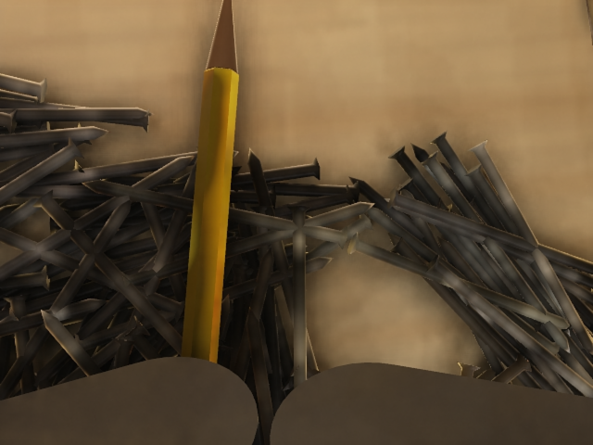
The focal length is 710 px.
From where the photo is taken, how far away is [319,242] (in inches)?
5.54

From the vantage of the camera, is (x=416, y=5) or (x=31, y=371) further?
(x=416, y=5)

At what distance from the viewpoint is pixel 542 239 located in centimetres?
15.0

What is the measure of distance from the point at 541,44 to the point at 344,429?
104 millimetres

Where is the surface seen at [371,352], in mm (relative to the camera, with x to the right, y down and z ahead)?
(15, 26, 141)

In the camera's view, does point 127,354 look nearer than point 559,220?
Yes

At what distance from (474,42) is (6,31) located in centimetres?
9.4

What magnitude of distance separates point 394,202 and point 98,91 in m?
0.061

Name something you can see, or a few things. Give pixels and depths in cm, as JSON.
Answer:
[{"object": "yellow pencil", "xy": [208, 249], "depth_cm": 12.4}]

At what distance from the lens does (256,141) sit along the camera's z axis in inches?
5.50

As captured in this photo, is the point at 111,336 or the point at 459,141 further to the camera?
the point at 459,141

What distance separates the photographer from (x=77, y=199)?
0.129 metres

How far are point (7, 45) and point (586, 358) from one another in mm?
130

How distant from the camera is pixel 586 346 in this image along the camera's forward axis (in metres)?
0.145

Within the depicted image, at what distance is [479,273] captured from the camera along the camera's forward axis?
0.144 m

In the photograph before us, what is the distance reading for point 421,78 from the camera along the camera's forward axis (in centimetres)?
14.7

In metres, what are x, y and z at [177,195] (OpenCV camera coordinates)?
(-0.022, -0.005, 0.132)

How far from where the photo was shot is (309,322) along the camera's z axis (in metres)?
0.139
